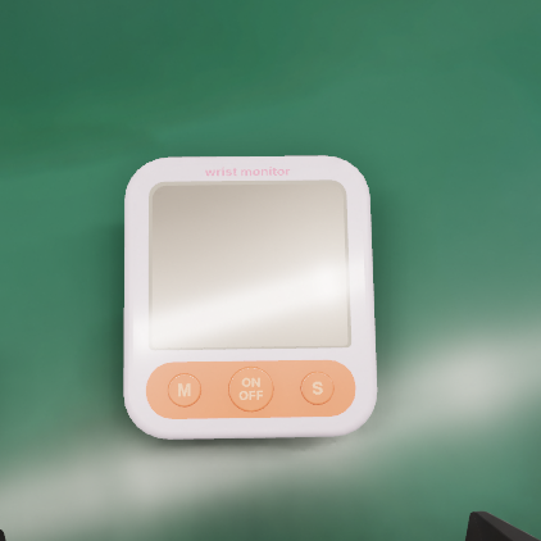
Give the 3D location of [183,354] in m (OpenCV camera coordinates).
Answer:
(-0.024, 0.023, 0.152)

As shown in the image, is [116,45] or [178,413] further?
[116,45]

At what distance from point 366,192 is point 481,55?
0.309 ft

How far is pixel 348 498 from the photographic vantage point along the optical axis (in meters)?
0.16

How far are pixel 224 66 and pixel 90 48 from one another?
5.0 cm

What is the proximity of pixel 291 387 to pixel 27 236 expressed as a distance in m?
0.10

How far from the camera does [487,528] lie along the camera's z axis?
0.321ft

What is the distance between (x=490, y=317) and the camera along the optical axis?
186 millimetres

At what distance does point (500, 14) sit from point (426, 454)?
16.6 cm

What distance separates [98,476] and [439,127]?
0.540 ft

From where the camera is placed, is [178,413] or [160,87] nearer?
[178,413]

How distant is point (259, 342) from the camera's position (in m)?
0.15

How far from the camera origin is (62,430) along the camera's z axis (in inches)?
6.52

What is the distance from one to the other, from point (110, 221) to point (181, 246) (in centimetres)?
4.5

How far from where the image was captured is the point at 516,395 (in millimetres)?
177

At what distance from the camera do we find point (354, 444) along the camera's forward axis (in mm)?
169

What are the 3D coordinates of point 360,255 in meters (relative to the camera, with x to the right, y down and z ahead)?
(0.025, -0.003, 0.161)

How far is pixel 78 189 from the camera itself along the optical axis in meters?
0.20

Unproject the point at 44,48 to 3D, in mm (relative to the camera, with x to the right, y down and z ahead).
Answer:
(-83, -79, 216)

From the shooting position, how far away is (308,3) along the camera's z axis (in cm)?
22.8
